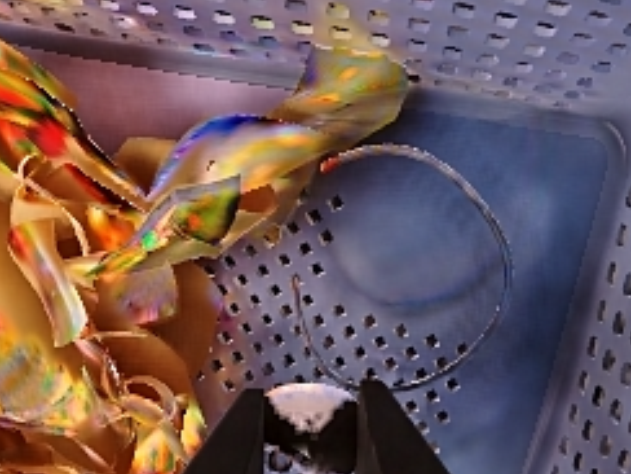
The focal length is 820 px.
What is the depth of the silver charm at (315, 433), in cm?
11.5
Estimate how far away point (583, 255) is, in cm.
14.9
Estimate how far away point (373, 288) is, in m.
0.152
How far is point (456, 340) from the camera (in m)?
0.151
